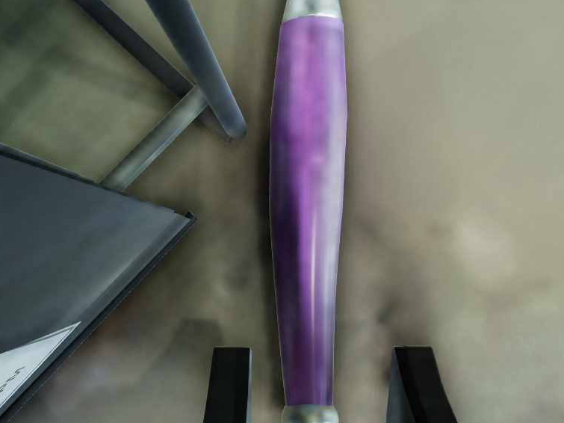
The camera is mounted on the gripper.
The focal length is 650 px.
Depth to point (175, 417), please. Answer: About 13.9 cm
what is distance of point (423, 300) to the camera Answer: About 13.8 cm
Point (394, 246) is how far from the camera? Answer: About 13.9 cm
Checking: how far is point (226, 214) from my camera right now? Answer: About 14.3 cm
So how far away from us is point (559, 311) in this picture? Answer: About 13.6 cm
